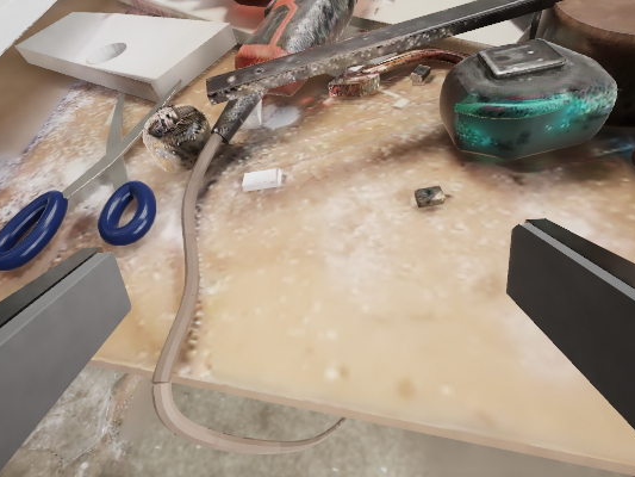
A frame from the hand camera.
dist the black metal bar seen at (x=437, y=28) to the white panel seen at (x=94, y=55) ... 301 mm
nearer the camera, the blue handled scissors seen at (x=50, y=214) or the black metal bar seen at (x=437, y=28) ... the black metal bar
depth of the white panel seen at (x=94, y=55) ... 308 mm
